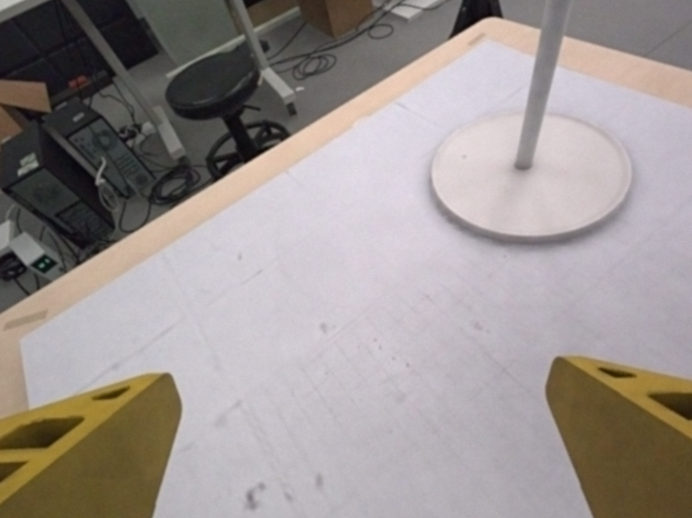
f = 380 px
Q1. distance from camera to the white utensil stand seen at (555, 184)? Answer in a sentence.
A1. From where the picture was taken, the white utensil stand seen at (555, 184) is about 0.407 m away.

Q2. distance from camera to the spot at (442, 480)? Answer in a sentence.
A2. From where the picture was taken, the spot at (442, 480) is about 0.285 m away.

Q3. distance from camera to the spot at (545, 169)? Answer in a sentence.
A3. From where the picture was taken, the spot at (545, 169) is about 0.422 m away.

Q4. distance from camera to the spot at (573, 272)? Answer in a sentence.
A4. From where the picture was taken, the spot at (573, 272) is about 0.357 m away.

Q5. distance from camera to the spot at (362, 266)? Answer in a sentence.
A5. From where the picture was taken, the spot at (362, 266) is about 0.419 m away.

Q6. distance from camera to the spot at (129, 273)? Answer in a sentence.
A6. From where the picture was taken, the spot at (129, 273) is about 0.500 m away.

